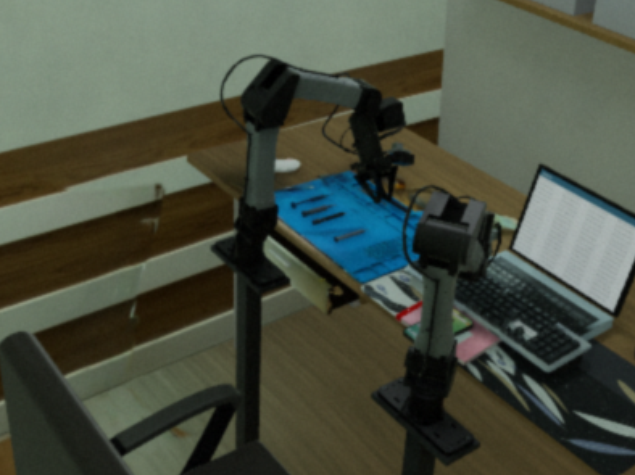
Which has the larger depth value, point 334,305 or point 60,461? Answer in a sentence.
Comparing point 60,461 and point 334,305, the more distant object is point 334,305.
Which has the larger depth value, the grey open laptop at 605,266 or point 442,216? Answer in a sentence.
Comparing point 442,216 and the grey open laptop at 605,266, the more distant object is the grey open laptop at 605,266.
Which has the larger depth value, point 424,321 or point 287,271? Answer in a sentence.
Comparing point 287,271 and point 424,321, the more distant object is point 287,271.
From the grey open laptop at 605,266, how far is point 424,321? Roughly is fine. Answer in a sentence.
The distance from the grey open laptop at 605,266 to point 424,321 is 2ft.
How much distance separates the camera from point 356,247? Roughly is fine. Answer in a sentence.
The camera is separated from point 356,247 by 7ft.
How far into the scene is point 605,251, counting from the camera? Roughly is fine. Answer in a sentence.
In camera coordinates, point 605,251 has a depth of 6ft.
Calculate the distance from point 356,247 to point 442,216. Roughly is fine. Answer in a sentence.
A straight line from point 356,247 to point 442,216 would be 2ft long.
